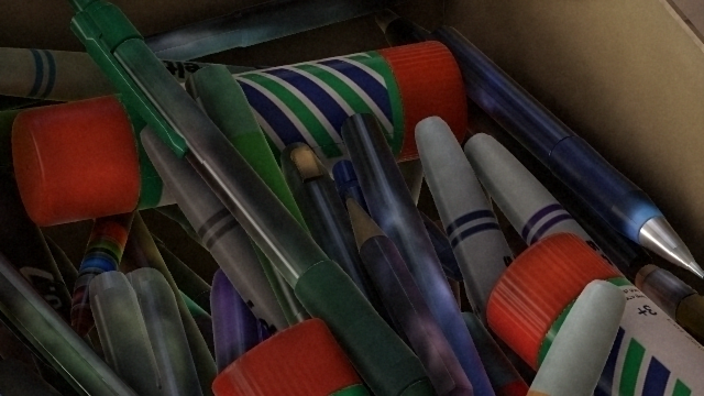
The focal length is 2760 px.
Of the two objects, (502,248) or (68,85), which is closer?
(502,248)

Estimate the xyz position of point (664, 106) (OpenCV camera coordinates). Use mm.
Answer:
(65, -19, 576)

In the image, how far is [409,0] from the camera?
0.678m

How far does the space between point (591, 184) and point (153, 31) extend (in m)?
0.121

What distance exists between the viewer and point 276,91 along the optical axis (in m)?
0.612

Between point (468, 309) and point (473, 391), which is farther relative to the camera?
point (468, 309)

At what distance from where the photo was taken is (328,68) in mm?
619

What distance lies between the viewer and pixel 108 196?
599 millimetres

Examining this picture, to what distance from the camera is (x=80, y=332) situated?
1.907 feet

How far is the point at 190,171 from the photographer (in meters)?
0.585

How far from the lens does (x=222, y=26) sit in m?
0.647

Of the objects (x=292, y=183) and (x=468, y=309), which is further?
(x=468, y=309)

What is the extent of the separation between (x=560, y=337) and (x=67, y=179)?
12.5 cm

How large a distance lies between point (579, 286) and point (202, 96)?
0.093 meters

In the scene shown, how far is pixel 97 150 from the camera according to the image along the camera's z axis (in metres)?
0.595

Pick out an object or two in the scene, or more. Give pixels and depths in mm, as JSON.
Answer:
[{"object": "pencil", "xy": [419, 337], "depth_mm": 550}, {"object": "pen", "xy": [102, 30], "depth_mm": 593}]

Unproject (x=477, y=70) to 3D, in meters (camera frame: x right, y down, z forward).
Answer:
(0.029, -0.029, 0.624)

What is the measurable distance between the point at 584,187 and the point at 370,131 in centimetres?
5.0
